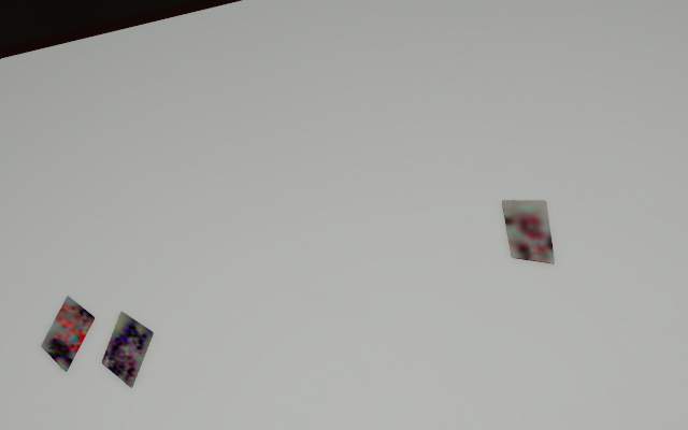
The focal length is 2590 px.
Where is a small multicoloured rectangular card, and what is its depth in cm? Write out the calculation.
Pixel: (58, 338)
Edges: (51, 325), (82, 341)
Span in the image = √((82 − 51)² + (341 − 325)²) = 35 px
Actual span ≈ 3.2 cm
Distance = focal length × actual span ÷ span in the image = 2590 × 3.2 ÷ 35 = 236.8 cm
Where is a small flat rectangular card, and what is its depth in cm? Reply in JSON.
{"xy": [517, 217], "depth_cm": 259.6}
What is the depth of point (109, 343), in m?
2.373
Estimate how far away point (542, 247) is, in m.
2.577
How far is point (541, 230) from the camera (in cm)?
259.2
